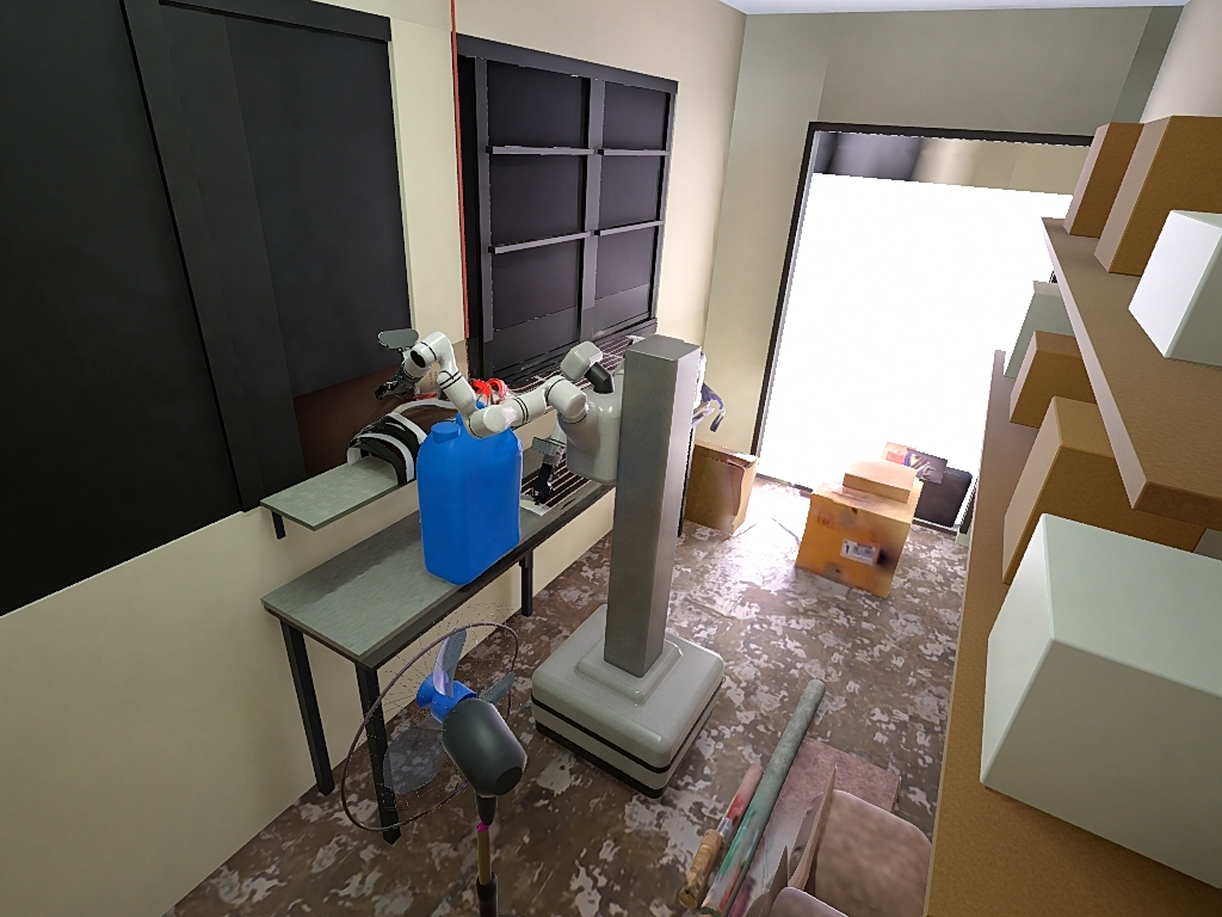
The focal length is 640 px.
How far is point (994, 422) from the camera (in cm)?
166.4
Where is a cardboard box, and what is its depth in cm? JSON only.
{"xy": [845, 551], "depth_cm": 320.4}
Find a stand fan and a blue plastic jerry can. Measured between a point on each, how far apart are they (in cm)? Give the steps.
Stand fan: at (498, 771), depth ≈ 110.8 cm
Blue plastic jerry can: at (452, 494), depth ≈ 167.8 cm
Gap across the image ≈ 49.9 cm
Depth gap = 167.8 - 110.8 = 57.0 cm
Straight-line distance = √(gap across the image² + depth gap²) = √(49.9² + 57.0²) = 75.8 cm
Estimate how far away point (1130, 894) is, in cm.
60.5
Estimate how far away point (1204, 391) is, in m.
0.534
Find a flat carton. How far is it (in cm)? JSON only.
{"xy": [892, 479], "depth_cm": 320.5}
